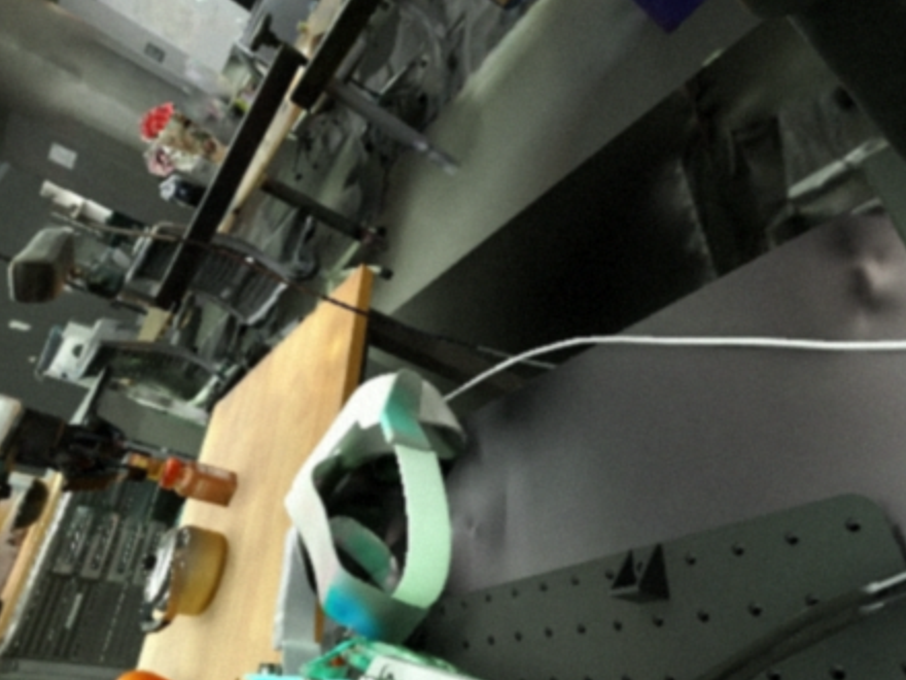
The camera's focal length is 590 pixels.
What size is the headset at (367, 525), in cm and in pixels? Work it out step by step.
Physical size ≈ 19.5 cm
Opposite edges: (351, 644), (388, 373)
Size in pixels = √((388 - 351)² + (644 - 373)²) = 274 px
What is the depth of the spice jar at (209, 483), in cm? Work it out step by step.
Physical size ≈ 8.4 cm
Opposite edges: (179, 475), (234, 491)
Size in pixels = √((234 - 179)² + (491 - 475)²) = 57 px
Distance = focal length × physical size / size in pixels = 590 × 8.4 / 57 = 86.9 cm
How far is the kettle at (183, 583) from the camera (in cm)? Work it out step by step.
Physical size ≈ 7.2 cm
Opposite edges: (164, 575), (213, 597)
Size in pixels = √((213 - 164)² + (597 - 575)²) = 54 px
Distance = focal length × physical size / size in pixels = 590 × 7.2 / 54 = 78.7 cm
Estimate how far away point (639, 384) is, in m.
0.370
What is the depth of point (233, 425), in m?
1.071
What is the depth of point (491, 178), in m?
2.367
